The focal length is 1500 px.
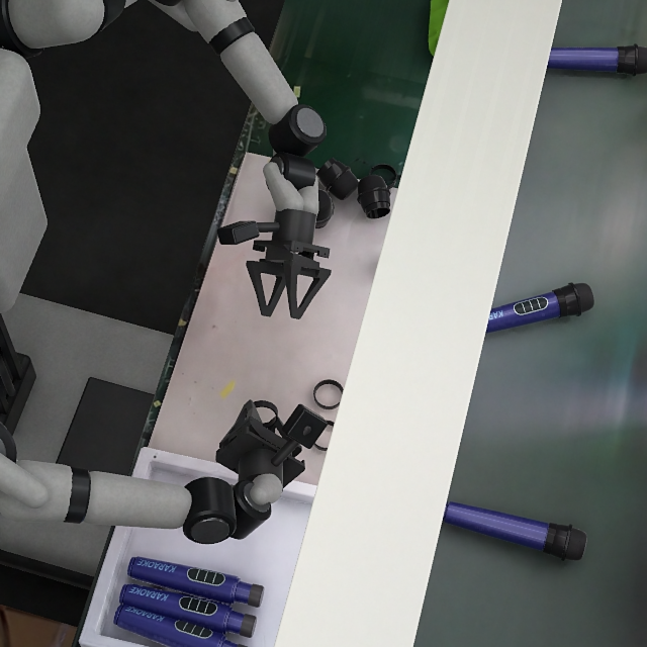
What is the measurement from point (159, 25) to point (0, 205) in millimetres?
1494

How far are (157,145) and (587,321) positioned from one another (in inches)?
50.48

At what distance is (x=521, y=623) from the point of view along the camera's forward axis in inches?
80.11

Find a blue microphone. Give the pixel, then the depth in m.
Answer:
(557, 303), 2.198 m

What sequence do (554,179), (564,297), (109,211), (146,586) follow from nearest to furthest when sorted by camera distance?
(146,586)
(564,297)
(554,179)
(109,211)

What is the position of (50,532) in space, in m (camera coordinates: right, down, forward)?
(-0.476, 0.363, 2.617)

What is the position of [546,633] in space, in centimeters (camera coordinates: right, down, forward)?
(30.1, 41.8, 203.0)

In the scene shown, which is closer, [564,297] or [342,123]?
[564,297]

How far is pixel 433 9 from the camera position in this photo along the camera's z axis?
2.436m

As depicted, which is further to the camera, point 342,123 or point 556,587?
point 342,123

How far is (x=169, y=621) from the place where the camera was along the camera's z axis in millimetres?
1961

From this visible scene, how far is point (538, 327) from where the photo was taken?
87.72 inches

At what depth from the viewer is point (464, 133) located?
785 mm

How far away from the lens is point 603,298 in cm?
225.1

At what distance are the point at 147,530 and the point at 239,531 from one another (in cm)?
26.0

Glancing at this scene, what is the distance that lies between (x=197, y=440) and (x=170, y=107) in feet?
4.253

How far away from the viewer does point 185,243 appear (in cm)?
310.4

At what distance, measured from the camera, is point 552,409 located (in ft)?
7.123
